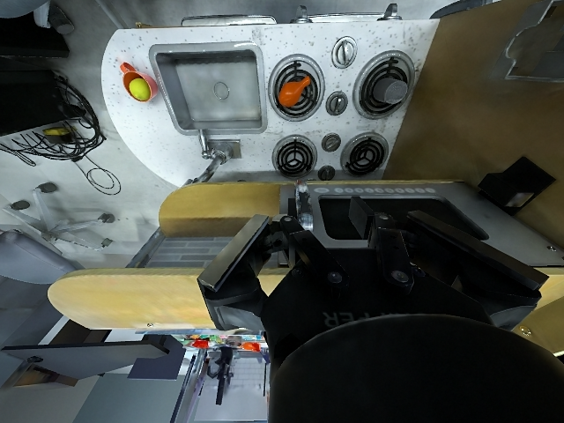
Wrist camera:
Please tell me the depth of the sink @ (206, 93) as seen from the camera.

500 millimeters.

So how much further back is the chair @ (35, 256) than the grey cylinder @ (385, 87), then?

668 millimeters.

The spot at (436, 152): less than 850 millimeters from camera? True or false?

True.

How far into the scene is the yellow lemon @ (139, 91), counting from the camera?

396 millimeters.

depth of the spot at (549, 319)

213 millimeters.

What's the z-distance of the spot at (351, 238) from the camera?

232 millimeters.

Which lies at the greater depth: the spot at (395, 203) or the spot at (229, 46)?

The spot at (229, 46).

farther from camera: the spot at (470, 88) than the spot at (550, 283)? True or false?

True.

